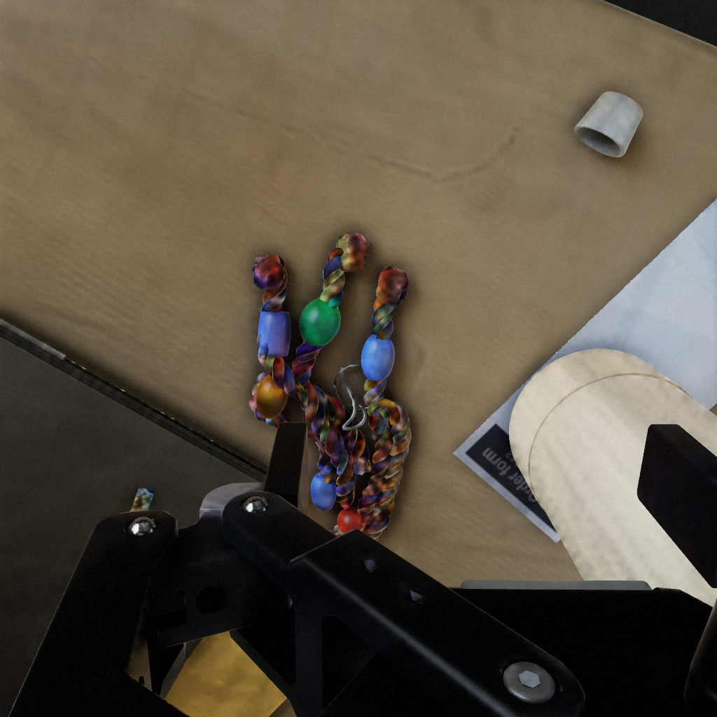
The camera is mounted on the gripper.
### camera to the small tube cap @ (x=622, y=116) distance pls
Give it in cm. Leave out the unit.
29.0

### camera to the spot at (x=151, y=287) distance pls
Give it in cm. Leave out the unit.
33.3

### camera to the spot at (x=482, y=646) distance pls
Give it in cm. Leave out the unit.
7.6

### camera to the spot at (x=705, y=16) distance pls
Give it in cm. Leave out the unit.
98.0

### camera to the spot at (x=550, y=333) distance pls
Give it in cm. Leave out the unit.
34.8

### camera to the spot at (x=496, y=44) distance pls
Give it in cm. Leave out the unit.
30.1

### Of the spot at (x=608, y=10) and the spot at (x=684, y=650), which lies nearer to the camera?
spot at (x=684, y=650)

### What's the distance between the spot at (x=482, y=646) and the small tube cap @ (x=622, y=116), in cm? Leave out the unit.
28.0

